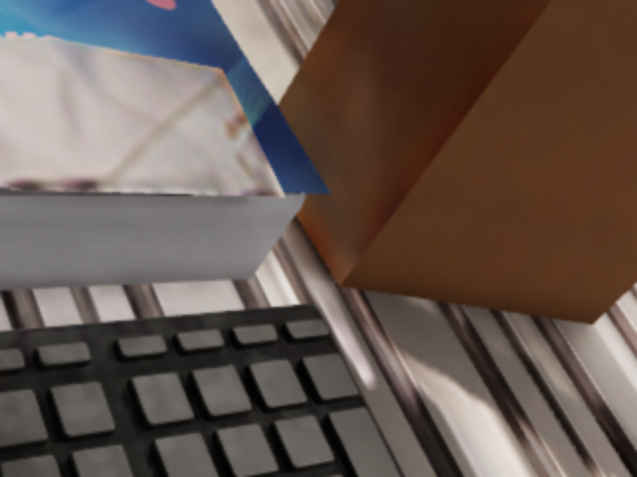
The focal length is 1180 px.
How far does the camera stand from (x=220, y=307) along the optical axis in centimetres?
37.7

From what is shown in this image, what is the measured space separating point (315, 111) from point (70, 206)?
115 mm

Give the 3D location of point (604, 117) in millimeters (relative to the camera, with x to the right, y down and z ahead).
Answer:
(87, -37, 365)

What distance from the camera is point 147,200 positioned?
33.0 centimetres

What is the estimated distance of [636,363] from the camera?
459 millimetres

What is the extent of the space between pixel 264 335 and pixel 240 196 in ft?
0.136

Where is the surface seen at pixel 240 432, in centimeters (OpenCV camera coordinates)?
(-2.1, 5.3, 32.2)

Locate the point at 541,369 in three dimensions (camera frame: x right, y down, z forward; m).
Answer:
(0.079, 0.046, 0.431)

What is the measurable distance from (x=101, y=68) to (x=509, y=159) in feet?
0.426

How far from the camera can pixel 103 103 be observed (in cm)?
32.5

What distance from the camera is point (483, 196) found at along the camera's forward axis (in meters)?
0.385

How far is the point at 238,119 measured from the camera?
35.5 centimetres

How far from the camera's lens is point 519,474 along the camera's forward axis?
1.285ft

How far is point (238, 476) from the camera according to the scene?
1.025 ft

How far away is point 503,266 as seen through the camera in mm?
418
